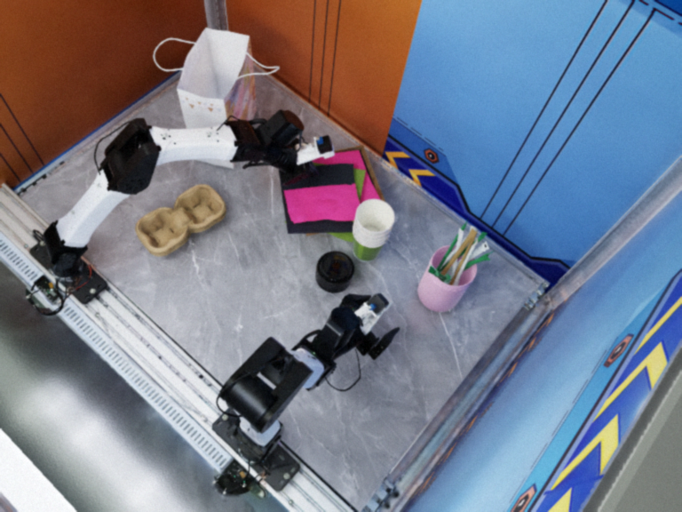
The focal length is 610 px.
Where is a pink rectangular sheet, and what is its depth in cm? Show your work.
Position in the image: (325, 203)
Edges: (286, 205), (359, 202)
Span in pixels = sqrt((359 - 286)^2 + (205 - 202)^2) = 73 px
True span: about 18.1 cm
Depth = focal length * true span / span in pixels = 610 * 18.1 / 73 = 151.2 cm
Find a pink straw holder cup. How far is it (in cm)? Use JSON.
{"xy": [442, 294], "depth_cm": 140.0}
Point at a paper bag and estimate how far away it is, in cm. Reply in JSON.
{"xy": [227, 76], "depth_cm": 162.5}
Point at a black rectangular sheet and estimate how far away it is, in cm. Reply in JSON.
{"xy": [328, 226], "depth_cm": 149.2}
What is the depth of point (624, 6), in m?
0.973
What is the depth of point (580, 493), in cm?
44.4
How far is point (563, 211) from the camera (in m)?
1.377
